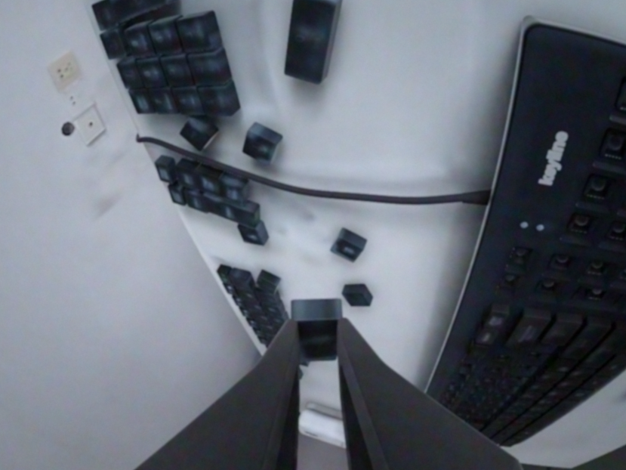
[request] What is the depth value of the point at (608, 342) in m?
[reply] 0.156 metres
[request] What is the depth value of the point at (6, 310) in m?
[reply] 0.716 metres
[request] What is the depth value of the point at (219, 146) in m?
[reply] 0.192 metres
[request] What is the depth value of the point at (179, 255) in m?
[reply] 1.366 metres
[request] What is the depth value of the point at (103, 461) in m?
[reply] 1.024 metres
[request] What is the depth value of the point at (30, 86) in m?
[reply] 0.695 metres
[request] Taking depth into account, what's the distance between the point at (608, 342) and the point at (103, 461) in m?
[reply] 1.478 metres
